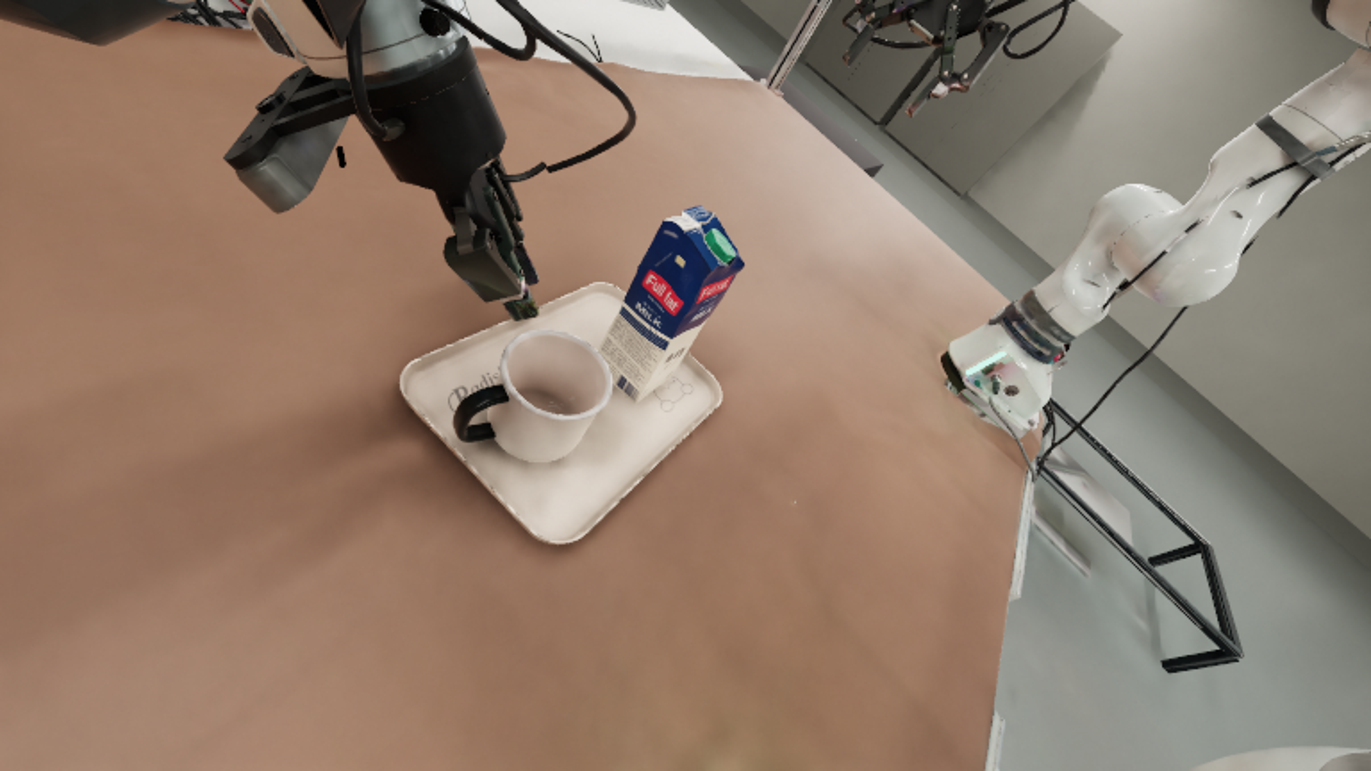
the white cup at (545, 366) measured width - 4.7 inches
